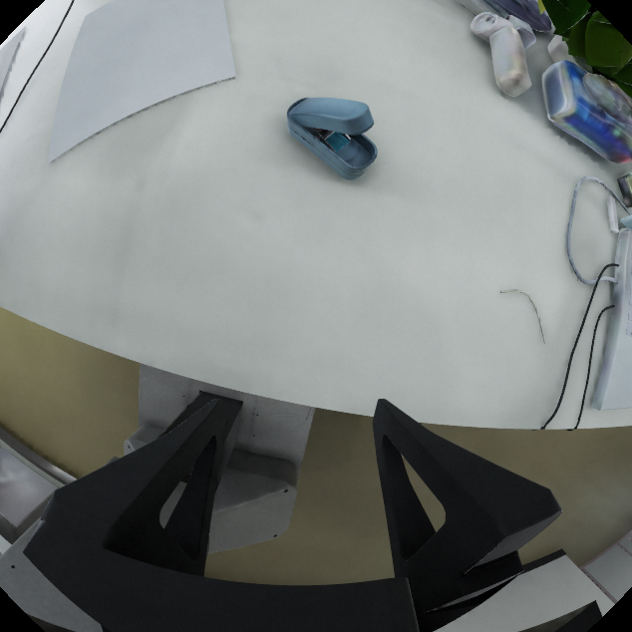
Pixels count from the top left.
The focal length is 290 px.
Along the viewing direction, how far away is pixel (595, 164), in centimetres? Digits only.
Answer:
20.4
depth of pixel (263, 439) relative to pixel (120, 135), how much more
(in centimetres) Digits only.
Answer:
54.5
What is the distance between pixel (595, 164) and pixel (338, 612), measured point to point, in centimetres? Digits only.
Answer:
46.4
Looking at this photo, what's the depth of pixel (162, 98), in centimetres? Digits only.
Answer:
17.4
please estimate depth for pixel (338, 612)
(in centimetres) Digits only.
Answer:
2.6
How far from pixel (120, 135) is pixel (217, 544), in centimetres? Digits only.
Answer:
80.1
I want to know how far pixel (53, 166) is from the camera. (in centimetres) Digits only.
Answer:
17.2
